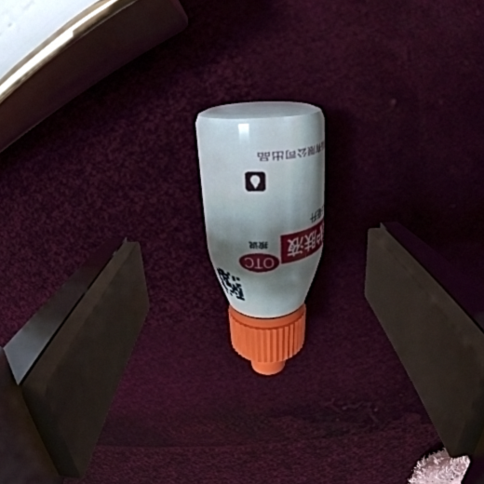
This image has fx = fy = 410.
Q: open gripper how much for the white bottle at (240, 161)?
A: roughly 26 millimetres
Q: For this image, determine the depth of the white bottle at (240, 161).
A: roughly 77 millimetres
Q: The white bottle at (240, 161), length end to end?
A: roughly 49 millimetres
